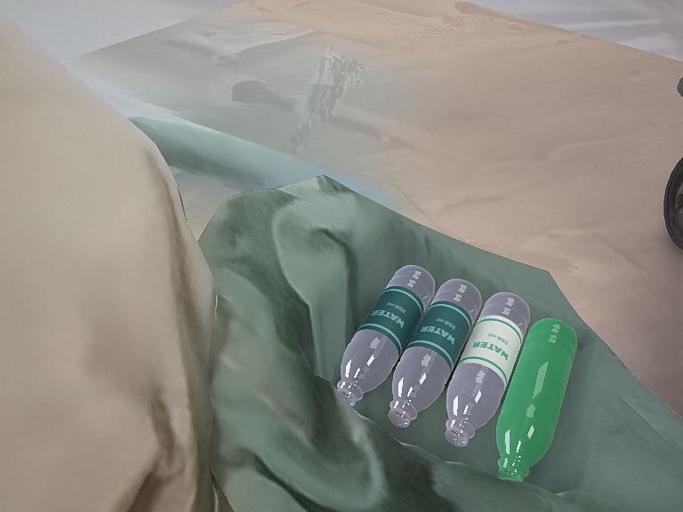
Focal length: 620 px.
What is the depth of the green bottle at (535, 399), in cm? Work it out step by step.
True span ≈ 5.1 cm
Edges: (507, 392), (560, 407)
Span in pixels = √((560 − 507)² + (407 − 392)²) = 55 px
Distance = focal length × true span / span in pixels = 620 × 5.1 / 55 = 57.5 cm
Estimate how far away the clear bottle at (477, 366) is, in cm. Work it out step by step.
True span ≈ 5.0 cm
Edges: (459, 360), (508, 378)
Span in pixels = √((508 − 459)² + (378 − 360)²) = 52 px
Distance = focal length × true span / span in pixels = 620 × 5.0 / 52 = 59.6 cm
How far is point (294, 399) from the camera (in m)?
0.508
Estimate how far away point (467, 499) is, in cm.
49.2
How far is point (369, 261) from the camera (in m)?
0.676
